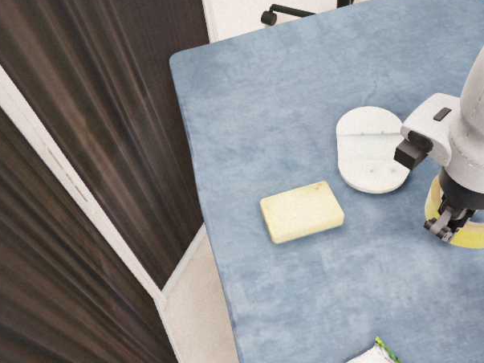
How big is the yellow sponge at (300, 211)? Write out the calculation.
Physical size ≈ 11.7 cm
Opposite edges: (265, 222), (337, 201)
Size in pixels = √((337 − 265)² + (222 − 201)²) = 75 px
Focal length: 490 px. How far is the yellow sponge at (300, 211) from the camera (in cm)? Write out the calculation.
Distance = focal length × physical size ÷ size in pixels = 490 × 11.7 ÷ 75 = 76.4 cm
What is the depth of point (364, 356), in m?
0.646
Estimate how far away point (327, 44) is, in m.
0.995
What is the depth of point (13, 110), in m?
0.751
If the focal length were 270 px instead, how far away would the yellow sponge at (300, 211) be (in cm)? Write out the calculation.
Distance = focal length × physical size ÷ size in pixels = 270 × 11.7 ÷ 75 = 42.1 cm
